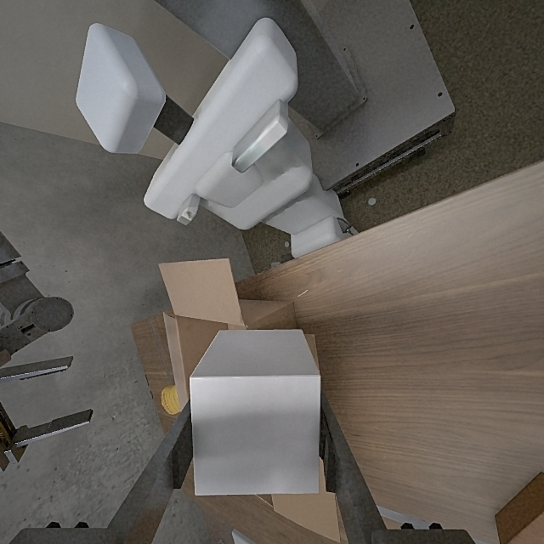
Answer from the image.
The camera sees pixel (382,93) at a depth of 65.2 centimeters.
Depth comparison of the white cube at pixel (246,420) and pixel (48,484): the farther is pixel (48,484).
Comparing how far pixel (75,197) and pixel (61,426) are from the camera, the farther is pixel (75,197).
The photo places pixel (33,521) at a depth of 64.8 centimeters.
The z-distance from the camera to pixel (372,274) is 32.9 centimeters.
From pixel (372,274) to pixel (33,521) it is 116.6 centimeters.
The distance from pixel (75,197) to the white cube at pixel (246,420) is 124.6 centimeters.
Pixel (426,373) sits 30.9 centimeters from the camera.
